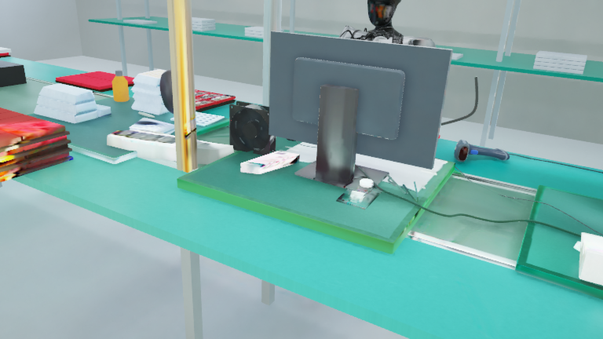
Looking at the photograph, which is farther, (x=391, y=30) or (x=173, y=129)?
(x=391, y=30)

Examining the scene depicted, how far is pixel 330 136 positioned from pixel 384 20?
742mm

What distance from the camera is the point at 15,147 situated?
1.24 meters

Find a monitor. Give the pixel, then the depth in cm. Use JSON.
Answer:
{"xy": [352, 108], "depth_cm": 115.6}

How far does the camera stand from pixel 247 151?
144.3cm

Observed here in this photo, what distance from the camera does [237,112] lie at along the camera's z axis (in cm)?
143.2

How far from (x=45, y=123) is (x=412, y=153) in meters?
1.05

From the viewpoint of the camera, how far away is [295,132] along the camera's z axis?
1.32 m

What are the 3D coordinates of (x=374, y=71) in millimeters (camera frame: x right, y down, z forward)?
(175, -235, 1119)

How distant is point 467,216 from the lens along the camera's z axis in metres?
1.13

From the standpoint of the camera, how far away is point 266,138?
4.696 ft

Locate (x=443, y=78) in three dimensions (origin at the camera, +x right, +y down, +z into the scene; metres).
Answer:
(0.323, -0.206, 1.070)

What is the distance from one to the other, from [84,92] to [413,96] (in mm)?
1185

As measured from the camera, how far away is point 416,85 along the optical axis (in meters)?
1.11

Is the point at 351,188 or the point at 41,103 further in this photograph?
the point at 41,103

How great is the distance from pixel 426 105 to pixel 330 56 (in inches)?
10.77

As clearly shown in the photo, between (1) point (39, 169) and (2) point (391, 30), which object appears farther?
(2) point (391, 30)

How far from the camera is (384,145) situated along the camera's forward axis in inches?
46.97

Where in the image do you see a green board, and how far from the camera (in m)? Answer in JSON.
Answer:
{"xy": [551, 244], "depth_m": 1.004}
